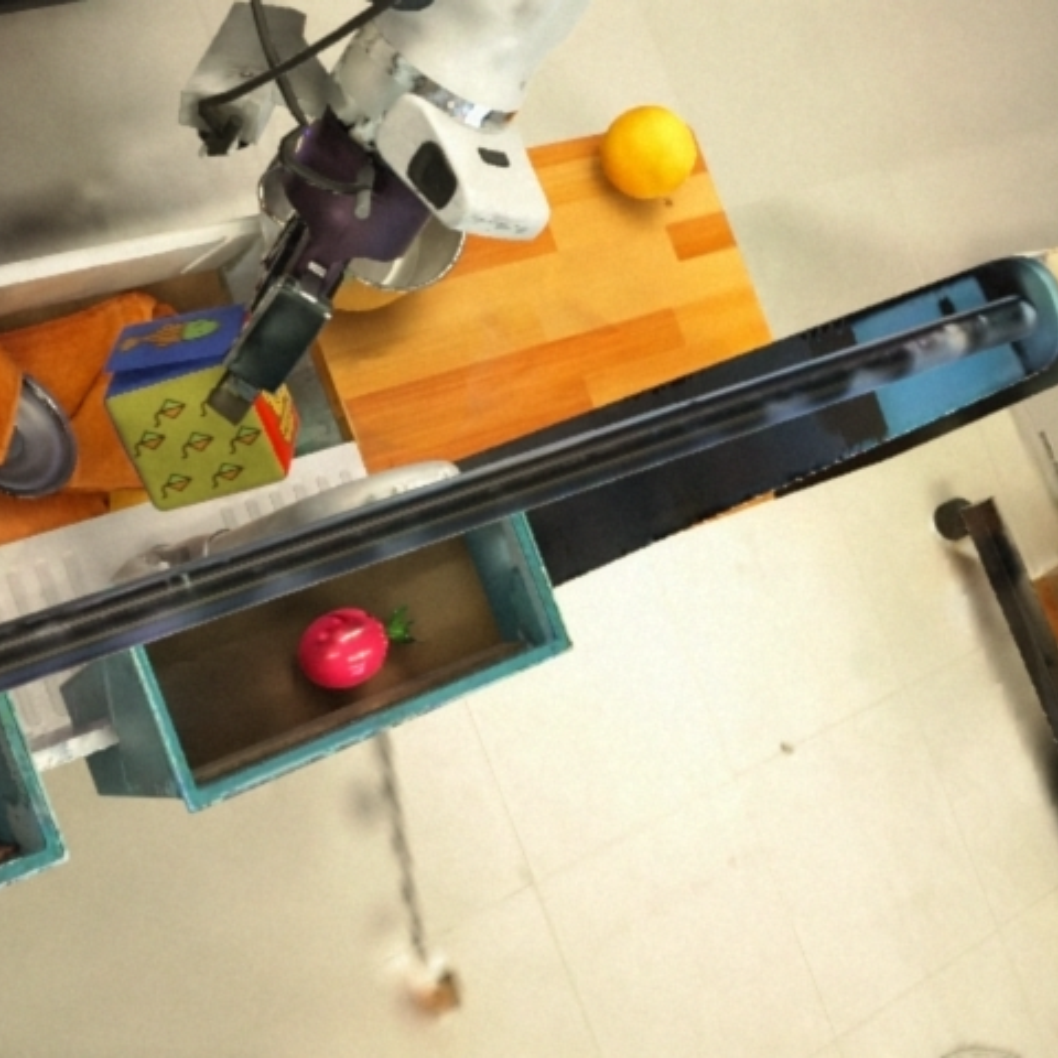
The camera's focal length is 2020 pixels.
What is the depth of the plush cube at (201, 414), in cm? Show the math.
Physical span ≈ 10.5 cm
Opposite edges: (175, 315), (222, 495)
Span in pixels = sqrt((222 - 175)^2 + (495 - 315)^2) = 186 px
Distance = focal length * physical span / span in pixels = 2020 * 10.5 / 186 = 114.0 cm
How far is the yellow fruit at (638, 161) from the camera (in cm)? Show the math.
Physical span ≈ 6.5 cm
Opposite edges: (615, 186), (680, 120)
Span in pixels = sqrt((680 - 615)^2 + (186 - 120)^2) = 93 px
Distance = focal length * physical span / span in pixels = 2020 * 6.5 / 93 = 141.2 cm
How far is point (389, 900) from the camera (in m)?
1.899
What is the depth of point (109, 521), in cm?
117.7
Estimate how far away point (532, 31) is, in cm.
94.2
